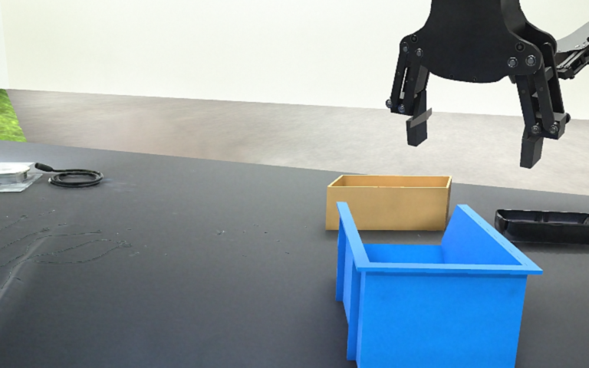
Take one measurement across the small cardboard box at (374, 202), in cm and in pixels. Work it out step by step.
Physical size ≈ 14.4 cm
Endpoints: (326, 202), (449, 203)
Size in pixels = √((449 − 326)² + (203 − 202)²) = 123 px
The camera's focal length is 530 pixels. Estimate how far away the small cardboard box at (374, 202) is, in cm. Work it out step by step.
Depth = focal length × physical size / size in pixels = 530 × 14.4 / 123 = 62.0 cm
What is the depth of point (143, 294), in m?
0.450
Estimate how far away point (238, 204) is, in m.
0.719
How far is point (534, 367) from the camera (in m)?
0.359
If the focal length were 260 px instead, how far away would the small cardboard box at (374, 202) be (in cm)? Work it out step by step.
Depth = focal length × physical size / size in pixels = 260 × 14.4 / 123 = 30.4 cm
